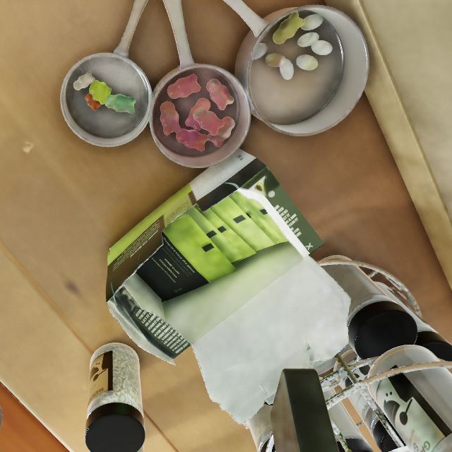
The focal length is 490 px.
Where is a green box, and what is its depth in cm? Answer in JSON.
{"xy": [306, 301], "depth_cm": 30.1}
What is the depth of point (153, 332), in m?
0.331
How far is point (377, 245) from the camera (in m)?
0.424
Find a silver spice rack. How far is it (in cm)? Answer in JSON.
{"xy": [326, 366], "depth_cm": 45.9}
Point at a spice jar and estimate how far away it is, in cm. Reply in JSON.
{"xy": [115, 366], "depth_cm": 40.2}
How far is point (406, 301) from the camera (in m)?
0.449
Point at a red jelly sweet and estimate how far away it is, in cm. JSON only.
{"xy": [191, 140], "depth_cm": 36.2}
